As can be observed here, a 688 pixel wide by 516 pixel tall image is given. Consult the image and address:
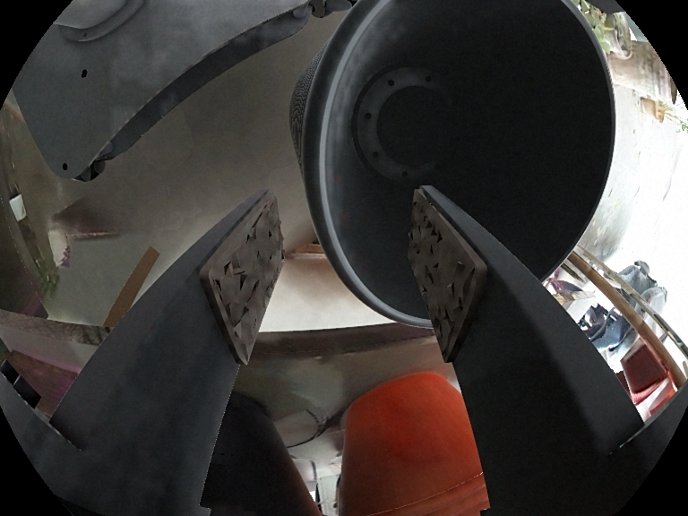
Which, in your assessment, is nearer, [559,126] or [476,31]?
[476,31]

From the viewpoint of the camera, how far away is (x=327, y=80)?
9.0 cm

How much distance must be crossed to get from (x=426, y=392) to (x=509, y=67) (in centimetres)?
40.4

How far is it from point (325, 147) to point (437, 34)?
18.8 centimetres

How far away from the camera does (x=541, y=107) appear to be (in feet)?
0.608

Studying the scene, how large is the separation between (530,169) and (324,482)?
1.189 metres

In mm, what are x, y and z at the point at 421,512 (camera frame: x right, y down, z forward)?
(74, 244, 152)

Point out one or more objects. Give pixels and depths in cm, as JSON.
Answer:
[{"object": "pot rack", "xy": [623, 303], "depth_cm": 37.5}]

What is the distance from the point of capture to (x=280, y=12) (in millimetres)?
195

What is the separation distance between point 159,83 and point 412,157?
0.337 meters

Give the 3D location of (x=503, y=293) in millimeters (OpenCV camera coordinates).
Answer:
(23, 5, 32)

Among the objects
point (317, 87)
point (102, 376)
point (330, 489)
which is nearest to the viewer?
point (102, 376)

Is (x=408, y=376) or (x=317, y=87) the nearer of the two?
(x=317, y=87)

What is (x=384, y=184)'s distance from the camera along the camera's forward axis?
1.051 ft

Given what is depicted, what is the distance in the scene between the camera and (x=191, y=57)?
199 mm

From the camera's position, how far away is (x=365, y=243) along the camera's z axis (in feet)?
0.649

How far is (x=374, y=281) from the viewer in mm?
179

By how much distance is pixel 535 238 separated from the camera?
235mm
